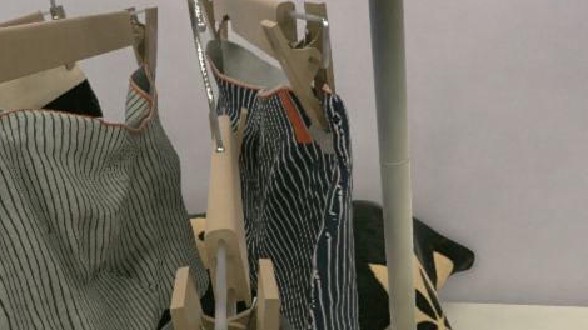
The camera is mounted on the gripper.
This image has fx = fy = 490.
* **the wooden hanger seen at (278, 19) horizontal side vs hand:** right
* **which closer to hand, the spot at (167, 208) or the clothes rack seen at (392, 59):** the clothes rack seen at (392, 59)
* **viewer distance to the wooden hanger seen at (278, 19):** 0.244 m
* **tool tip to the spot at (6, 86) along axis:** 0.244 m
